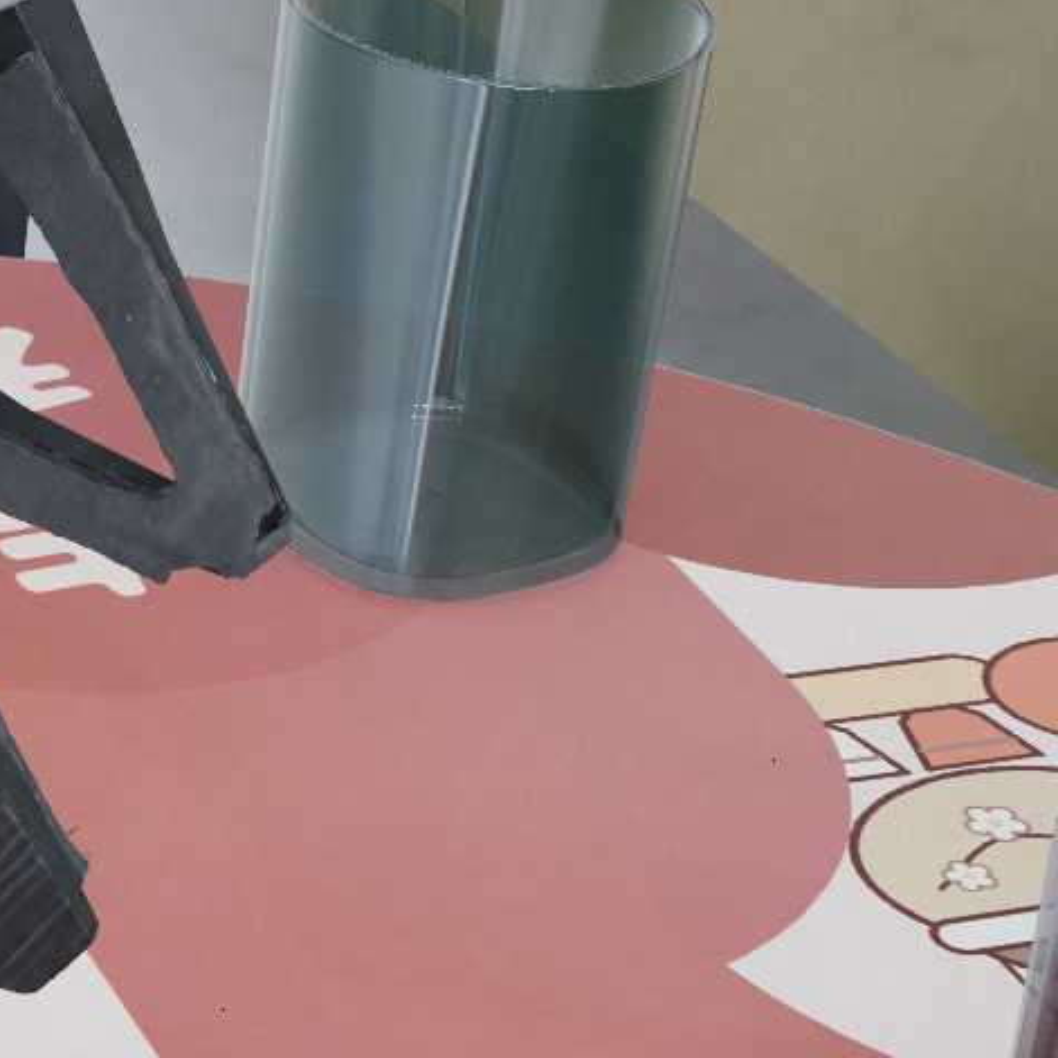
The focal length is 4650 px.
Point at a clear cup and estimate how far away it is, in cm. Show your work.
Position in the image: (389, 248)
Opposite edges: (256, 225), (666, 301)
Span in pixels = sqrt((666 - 256)^2 + (301 - 225)^2) = 417 px
Physical span ≈ 6.6 cm
Distance from the camera = focal length * physical span / span in pixels = 4650 * 6.6 / 417 = 73.6 cm
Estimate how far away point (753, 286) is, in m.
2.023
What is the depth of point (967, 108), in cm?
138.4
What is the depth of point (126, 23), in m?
2.222
